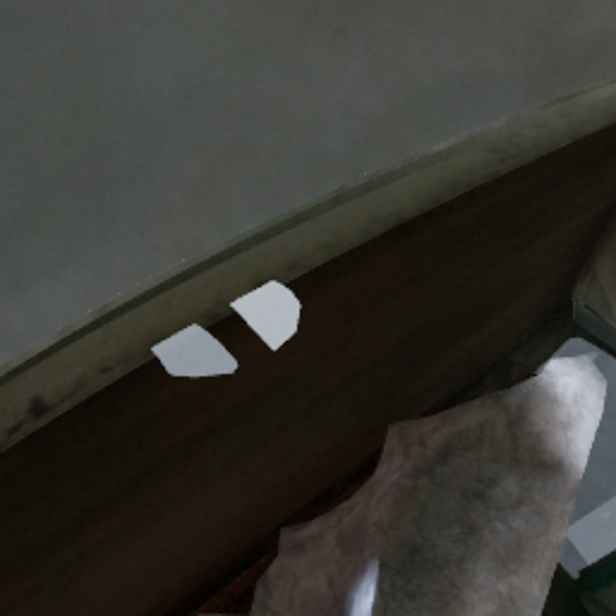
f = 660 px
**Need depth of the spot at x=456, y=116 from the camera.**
approx. 11.0 centimetres

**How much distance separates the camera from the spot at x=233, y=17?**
approx. 7.0 centimetres

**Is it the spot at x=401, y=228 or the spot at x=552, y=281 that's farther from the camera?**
the spot at x=552, y=281

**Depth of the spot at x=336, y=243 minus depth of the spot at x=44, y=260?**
approx. 5.4 centimetres

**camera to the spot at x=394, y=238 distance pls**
approx. 13.3 centimetres

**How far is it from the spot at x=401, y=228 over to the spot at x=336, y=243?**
approx. 1.6 centimetres

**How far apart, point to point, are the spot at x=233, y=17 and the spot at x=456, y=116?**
approx. 5.3 centimetres

